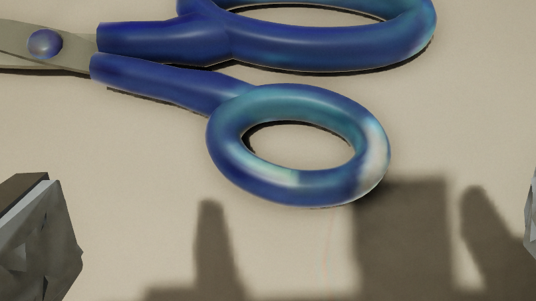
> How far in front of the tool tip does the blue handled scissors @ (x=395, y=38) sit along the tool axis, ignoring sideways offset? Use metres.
Around 0.086 metres to go.
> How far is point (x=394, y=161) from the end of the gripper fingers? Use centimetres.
My estimate: 8.2 centimetres.
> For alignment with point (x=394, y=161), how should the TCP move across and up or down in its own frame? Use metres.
You'd move 0.031 metres to the right and 0.020 metres down.
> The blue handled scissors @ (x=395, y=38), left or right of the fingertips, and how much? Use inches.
My estimate is 1.2 inches to the right.
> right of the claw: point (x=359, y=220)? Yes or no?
Yes.
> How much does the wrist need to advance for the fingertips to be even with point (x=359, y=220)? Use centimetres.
6.0 centimetres from the fingertips.
